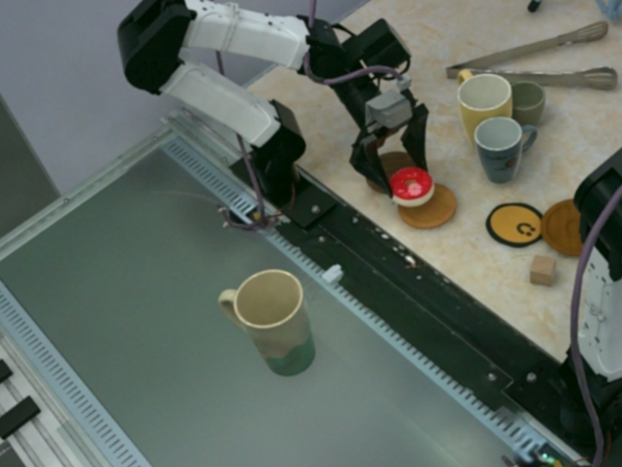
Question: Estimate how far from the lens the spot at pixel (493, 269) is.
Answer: About 135 centimeters

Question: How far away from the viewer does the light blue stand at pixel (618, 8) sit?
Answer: About 158 centimeters

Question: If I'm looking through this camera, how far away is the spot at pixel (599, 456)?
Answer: About 103 centimeters

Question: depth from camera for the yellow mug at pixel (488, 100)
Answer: About 149 centimeters

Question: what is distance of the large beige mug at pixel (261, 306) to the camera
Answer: About 128 centimeters

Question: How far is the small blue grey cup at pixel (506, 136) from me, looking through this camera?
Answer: About 144 centimeters

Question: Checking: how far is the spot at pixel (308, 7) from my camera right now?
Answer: About 180 centimeters

